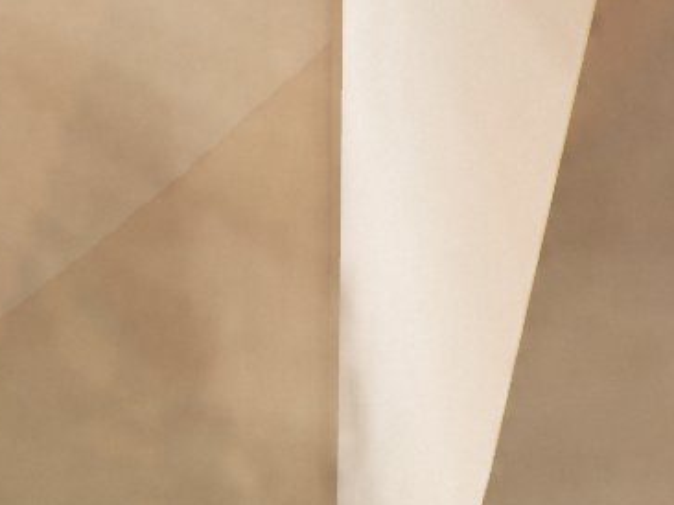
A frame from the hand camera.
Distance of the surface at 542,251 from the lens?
8.9 in
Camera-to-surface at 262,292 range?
9.1 in
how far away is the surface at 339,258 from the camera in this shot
8.9 in
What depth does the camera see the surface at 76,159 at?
8.0 in
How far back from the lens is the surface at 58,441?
10.6 in
